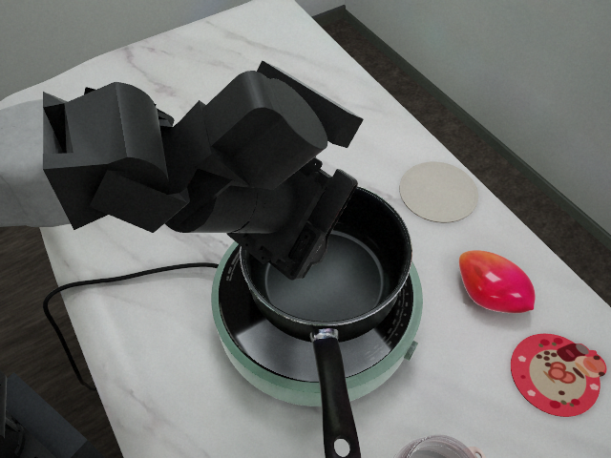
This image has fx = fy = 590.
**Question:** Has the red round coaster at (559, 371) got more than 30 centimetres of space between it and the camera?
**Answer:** yes

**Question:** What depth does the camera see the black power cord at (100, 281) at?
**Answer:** approximately 81.6 centimetres

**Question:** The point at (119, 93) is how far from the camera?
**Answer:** approximately 36.2 centimetres

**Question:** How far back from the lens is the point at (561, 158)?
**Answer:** approximately 175.7 centimetres

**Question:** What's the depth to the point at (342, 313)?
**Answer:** approximately 71.7 centimetres

